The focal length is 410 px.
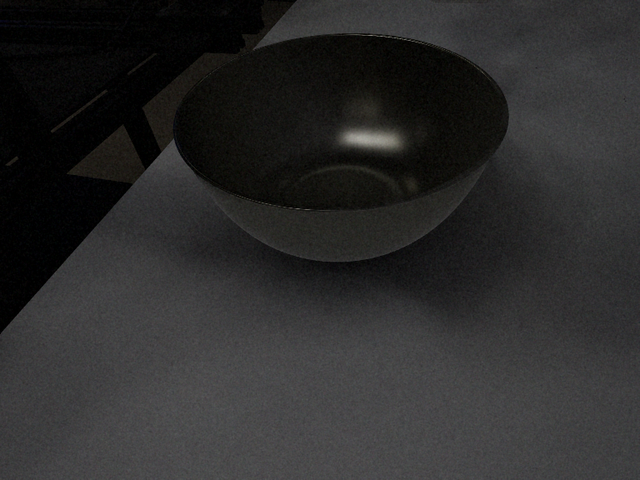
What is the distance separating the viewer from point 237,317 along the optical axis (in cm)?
27.5

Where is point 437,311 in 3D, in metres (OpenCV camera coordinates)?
(0.076, 0.046, 0.269)

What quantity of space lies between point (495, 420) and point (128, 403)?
20.5 cm

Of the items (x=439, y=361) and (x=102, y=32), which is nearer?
(x=439, y=361)

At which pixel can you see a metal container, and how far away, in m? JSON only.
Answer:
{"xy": [427, 130], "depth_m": 0.347}

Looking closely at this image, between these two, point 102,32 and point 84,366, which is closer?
point 84,366

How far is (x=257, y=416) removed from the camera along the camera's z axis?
23.0 centimetres

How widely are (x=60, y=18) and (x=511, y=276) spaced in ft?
2.788

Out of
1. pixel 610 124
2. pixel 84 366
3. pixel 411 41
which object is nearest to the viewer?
pixel 84 366

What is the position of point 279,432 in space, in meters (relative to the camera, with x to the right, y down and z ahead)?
(-0.022, 0.104, 0.224)

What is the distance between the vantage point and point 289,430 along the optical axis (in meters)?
0.224

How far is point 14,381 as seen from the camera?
0.254 metres

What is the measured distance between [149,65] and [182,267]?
422mm

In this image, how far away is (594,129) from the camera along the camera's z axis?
39.1 centimetres

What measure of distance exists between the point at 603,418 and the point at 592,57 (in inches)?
17.49

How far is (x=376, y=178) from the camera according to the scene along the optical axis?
36.1cm

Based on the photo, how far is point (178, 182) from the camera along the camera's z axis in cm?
37.6

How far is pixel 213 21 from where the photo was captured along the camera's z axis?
1.823 feet
